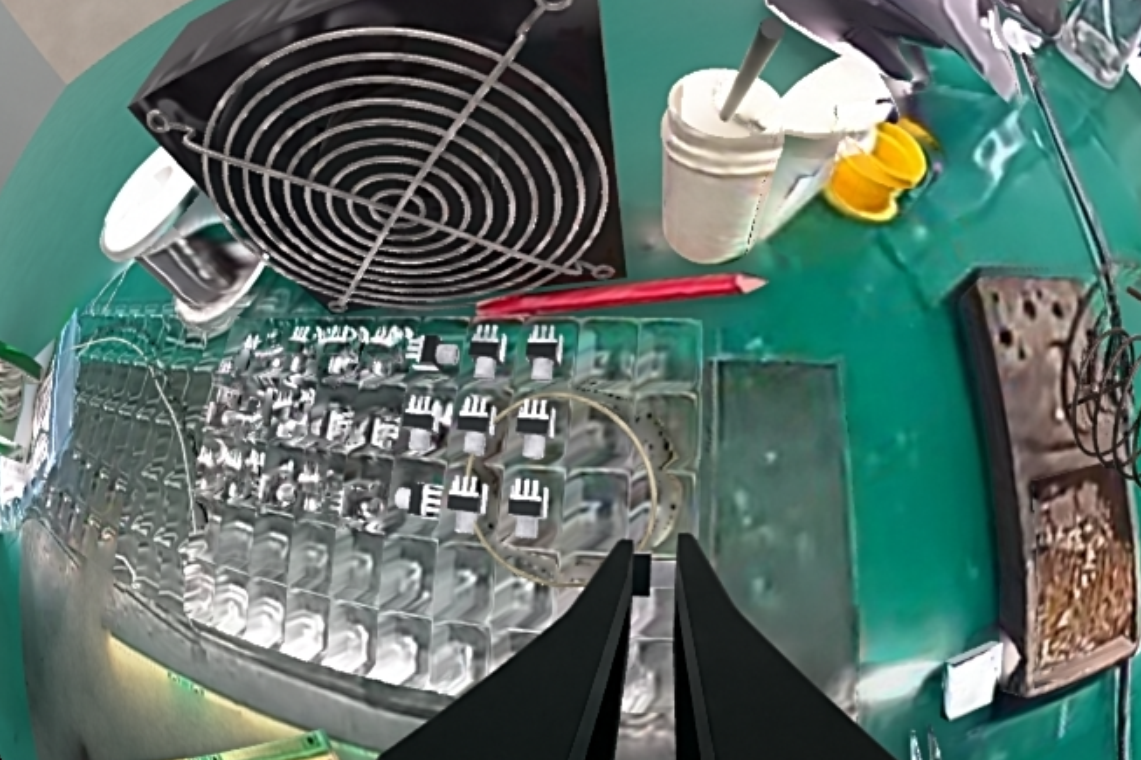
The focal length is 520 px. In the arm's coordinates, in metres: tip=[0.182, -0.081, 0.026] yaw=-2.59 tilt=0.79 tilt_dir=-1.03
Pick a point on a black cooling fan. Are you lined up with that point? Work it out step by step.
Black cooling fan: at (366, 89)
Where the gripper would land, going straight down: (655, 557)
Offset right in the picture ≈ -0.078 m
Offset up in the picture ≈ 0.103 m
Picture right, in the arm's axes = (cos(yaw), sin(yaw)) = (cos(-2.59), sin(-2.59)) = (-0.852, -0.524)
Picture up, in the arm's axes = (-sin(yaw), cos(yaw)) = (0.524, -0.852)
Move = offset right × picture right + offset up × picture up = -0.078 × (-0.852, -0.524) + 0.103 × (0.524, -0.852) = (0.120, -0.047) m
Target = tip + move = (0.182, -0.081) + (0.120, -0.047) = (0.302, -0.128) m
Length of the move = √(0.120² + (-0.047)²) = 0.129 m
Lined up (within 0.02 m)? 0.129 ≥ 0.02, so no
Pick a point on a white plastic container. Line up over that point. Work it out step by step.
White plastic container: at (743, 116)
Where the gripper would land, going straight down: (655, 557)
Offset right in the picture ≈ 0.025 m
Offset up in the picture ≈ 0.130 m
Picture right, in the arm's axes = (cos(yaw), sin(yaw)) = (cos(-2.59), sin(-2.59)) = (-0.852, -0.524)
Picture up, in the arm's axes = (-sin(yaw), cos(yaw)) = (0.524, -0.852)
Move = offset right × picture right + offset up × picture up = 0.025 × (-0.852, -0.524) + 0.130 × (0.524, -0.852) = (0.047, -0.124) m
Target = tip + move = (0.182, -0.081) + (0.047, -0.124) = (0.229, -0.205) m
Length of the move = √(0.047² + (-0.124)²) = 0.133 m
Lined up before moving (within 0.02 m)? 0.133 ≥ 0.02, so no
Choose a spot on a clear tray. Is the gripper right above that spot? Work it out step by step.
Clear tray: at (121, 460)
Where the gripper would land, going straight down: (655, 557)
Offset right in the picture ≈ -0.249 m
Offset up in the picture ≈ 0.003 m
Picture right, in the arm's axes = (cos(yaw), sin(yaw)) = (cos(-2.59), sin(-2.59)) = (-0.852, -0.524)
Picture up, in the arm's axes = (-sin(yaw), cos(yaw)) = (0.524, -0.852)
Move = offset right × picture right + offset up × picture up = -0.249 × (-0.852, -0.524) + 0.003 × (0.524, -0.852) = (0.214, 0.128) m
Target = tip + move = (0.182, -0.081) + (0.214, 0.128) = (0.396, 0.047) m
Length of the move = √(0.214² + 0.128²) = 0.249 m
Lined up (within 0.02 m)? 0.249 ≥ 0.02, so no
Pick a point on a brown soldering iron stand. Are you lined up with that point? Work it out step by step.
Brown soldering iron stand: at (1064, 376)
Where the gripper would land, going straight down: (655, 557)
Offset right in the picture ≈ 0.150 m
Offset up in the picture ≈ 0.055 m
Picture right, in the arm's axes = (cos(yaw), sin(yaw)) = (cos(-2.59), sin(-2.59)) = (-0.852, -0.524)
Picture up, in the arm's axes = (-sin(yaw), cos(yaw)) = (0.524, -0.852)
Move = offset right × picture right + offset up × picture up = 0.150 × (-0.852, -0.524) + 0.055 × (0.524, -0.852) = (-0.099, -0.125) m
Target = tip + move = (0.182, -0.081) + (-0.099, -0.125) = (0.083, -0.206) m
Length of the move = √((-0.099)² + (-0.125)²) = 0.159 m
Lined up (within 0.02 m)? 0.159 ≥ 0.02, so no
